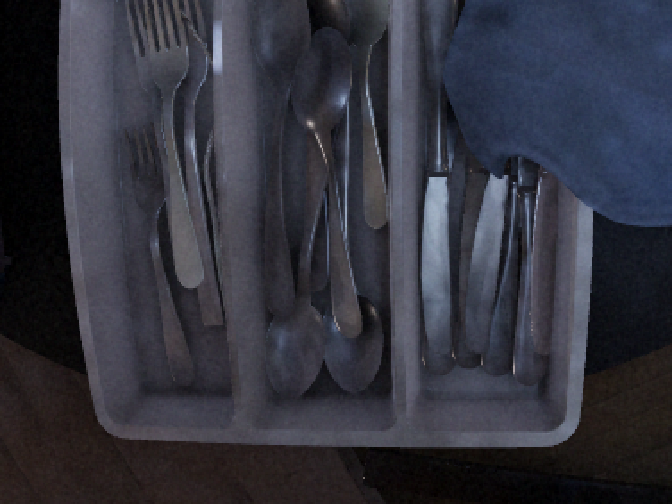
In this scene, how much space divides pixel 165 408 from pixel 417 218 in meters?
0.19

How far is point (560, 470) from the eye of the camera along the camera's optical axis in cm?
112.5

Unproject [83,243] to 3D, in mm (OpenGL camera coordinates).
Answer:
(-148, 8, -355)

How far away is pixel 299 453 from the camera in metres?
1.20

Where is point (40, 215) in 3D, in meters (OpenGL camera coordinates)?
(-0.201, 0.030, -0.404)

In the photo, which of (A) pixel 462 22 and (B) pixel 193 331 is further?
(B) pixel 193 331

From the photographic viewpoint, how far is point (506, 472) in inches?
44.28

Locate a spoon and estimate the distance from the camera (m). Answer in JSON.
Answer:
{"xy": [279, 16], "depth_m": 0.345}

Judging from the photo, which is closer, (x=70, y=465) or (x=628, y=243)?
(x=628, y=243)

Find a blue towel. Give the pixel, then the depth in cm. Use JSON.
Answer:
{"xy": [549, 65], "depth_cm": 28.2}

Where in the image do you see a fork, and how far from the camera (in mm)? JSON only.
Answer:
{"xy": [156, 100], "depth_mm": 367}

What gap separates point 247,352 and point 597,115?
22.6 cm

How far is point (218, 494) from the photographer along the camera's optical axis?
1.25m

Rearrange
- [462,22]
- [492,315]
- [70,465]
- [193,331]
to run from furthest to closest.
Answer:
[70,465] > [193,331] > [492,315] > [462,22]

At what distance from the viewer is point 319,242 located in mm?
367

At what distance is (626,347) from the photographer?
1.159 feet

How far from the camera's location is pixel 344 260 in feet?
1.17

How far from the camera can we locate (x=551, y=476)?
111.5 cm

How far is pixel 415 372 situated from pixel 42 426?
1221 millimetres

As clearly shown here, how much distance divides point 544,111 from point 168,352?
26.6cm
